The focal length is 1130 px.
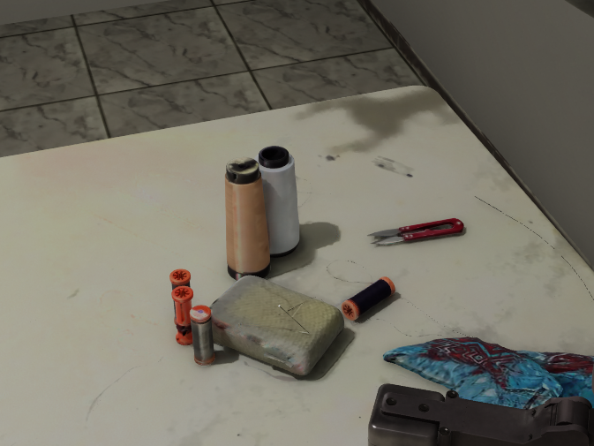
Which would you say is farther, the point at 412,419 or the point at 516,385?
the point at 516,385

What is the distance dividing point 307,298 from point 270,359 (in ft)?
0.234

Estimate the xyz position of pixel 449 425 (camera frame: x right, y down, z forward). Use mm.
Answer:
(91, 120, 679)

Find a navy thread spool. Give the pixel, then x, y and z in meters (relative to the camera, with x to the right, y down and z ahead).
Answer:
(364, 301), at (0.066, 0.076, 1.105)

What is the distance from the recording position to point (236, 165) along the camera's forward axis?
1.102 meters

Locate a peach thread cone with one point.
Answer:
[240, 188]

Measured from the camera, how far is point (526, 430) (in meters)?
0.673

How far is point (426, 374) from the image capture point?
103.7 cm

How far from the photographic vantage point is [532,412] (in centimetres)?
68.2

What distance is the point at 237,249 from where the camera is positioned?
113.6 centimetres

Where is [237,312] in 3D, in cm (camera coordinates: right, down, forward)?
(-5.6, 8.4, 106.4)

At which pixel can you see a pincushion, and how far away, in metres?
(261, 325), 1.049 metres

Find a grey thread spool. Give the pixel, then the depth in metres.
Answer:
(206, 353), 1.050 metres

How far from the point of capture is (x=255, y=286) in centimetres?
109.4

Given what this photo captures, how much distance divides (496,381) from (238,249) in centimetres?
29.0

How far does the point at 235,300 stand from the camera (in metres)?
1.078

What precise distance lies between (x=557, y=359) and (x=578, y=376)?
40 mm

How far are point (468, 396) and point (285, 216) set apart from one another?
27.6cm

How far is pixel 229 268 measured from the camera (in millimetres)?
1161

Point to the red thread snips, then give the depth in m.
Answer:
(415,231), 1.217 m

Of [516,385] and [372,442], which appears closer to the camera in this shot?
[372,442]
